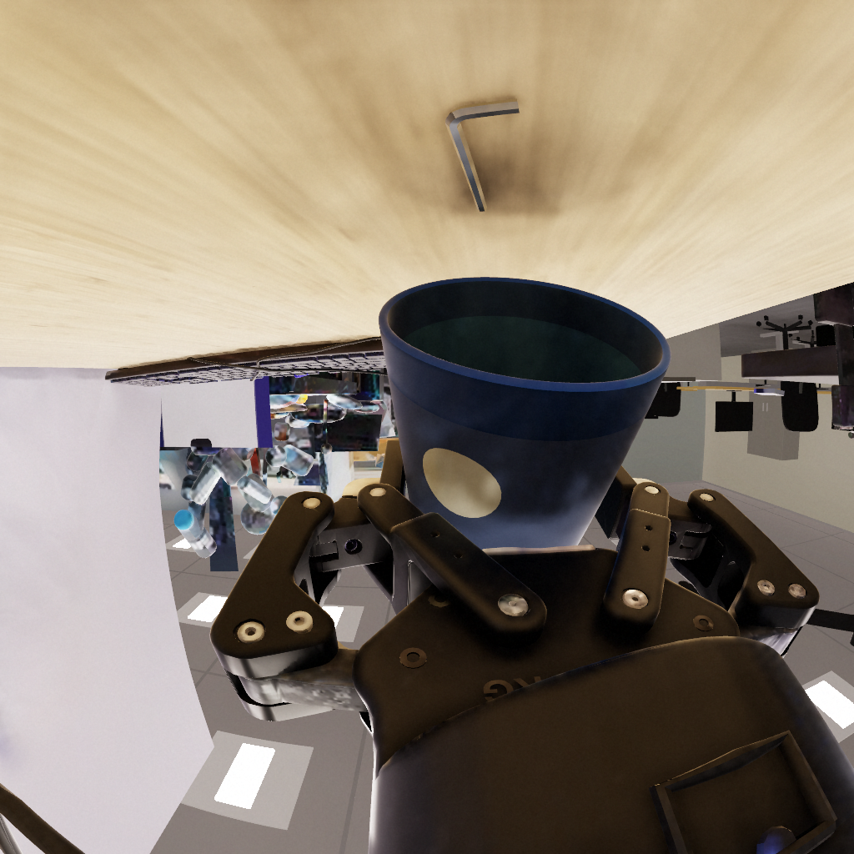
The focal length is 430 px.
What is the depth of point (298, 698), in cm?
7.1
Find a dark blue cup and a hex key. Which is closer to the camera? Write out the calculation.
Dark blue cup: at (524, 449), depth ≈ 9.6 cm
Hex key: at (479, 201), depth ≈ 12.0 cm
Comparison: 9.6 < 12.0
Answer: dark blue cup
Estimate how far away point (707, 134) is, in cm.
7.2
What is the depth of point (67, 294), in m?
0.160
